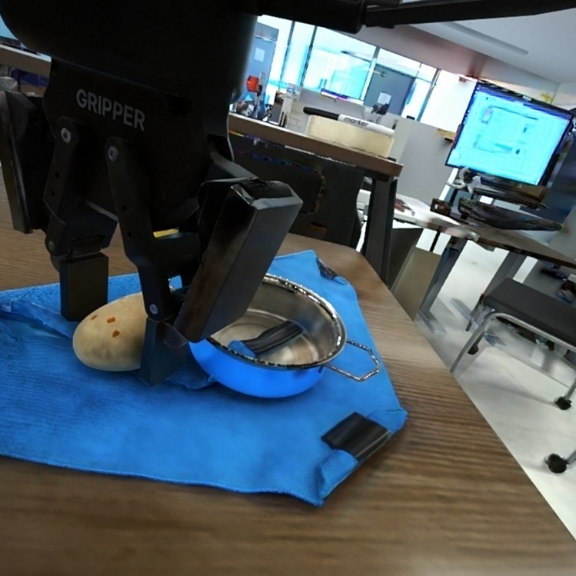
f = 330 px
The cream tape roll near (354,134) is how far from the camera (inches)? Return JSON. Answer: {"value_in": 15.4}
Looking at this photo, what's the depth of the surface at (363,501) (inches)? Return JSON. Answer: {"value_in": 6.1}
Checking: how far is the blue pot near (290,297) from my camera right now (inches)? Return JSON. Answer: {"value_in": 9.7}
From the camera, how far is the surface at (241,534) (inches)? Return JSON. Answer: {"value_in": 5.1}
